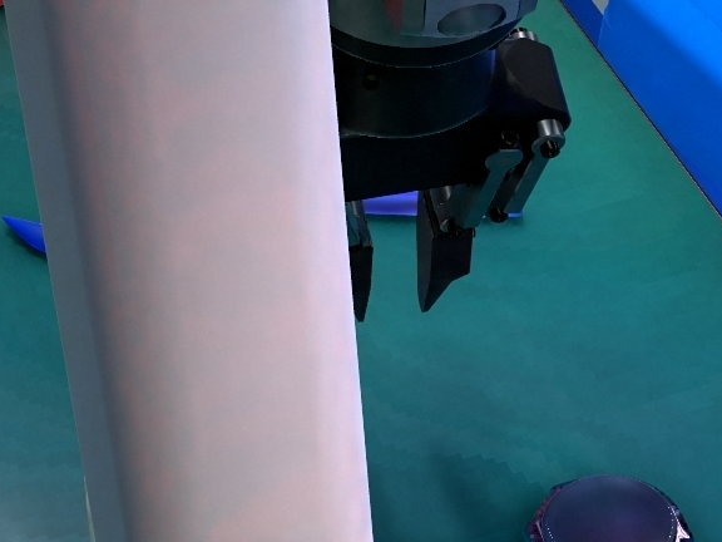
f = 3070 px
What is the direct line distance between the point at (618, 225) and the point at (302, 180), in metres?

0.580 metres

Which is nearer to the camera, would you say: the point at (618, 225) or the point at (302, 180)?

The point at (302, 180)

What depth does the camera see the point at (104, 290) at, in metres?

0.510 metres

Compute the depth of the point at (344, 240) in camera coordinates. Answer in metres.

0.523 metres

Which object, the point at (79, 185) or the point at (644, 122), has more distance to the camera?

The point at (644, 122)

Based on this photo, what's the distance between the point at (344, 240) and the point at (79, 185), in metres?

0.051 metres

What depth would a depth sensor at the camera report for the point at (593, 206), in metres?

1.084 metres

